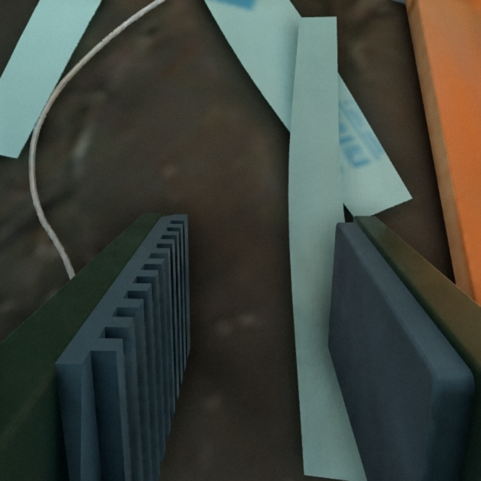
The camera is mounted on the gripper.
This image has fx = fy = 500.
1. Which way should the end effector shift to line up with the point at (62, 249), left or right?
For alignment with the point at (62, 249), the direction of travel is left.
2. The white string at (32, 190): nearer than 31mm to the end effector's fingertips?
no
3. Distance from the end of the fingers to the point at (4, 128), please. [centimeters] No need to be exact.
The distance separating the point at (4, 128) from the fingertips is 7cm.
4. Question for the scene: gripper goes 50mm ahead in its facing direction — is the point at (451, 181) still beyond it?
no
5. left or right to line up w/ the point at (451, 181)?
Compared with the jaws, the point at (451, 181) is off to the right.
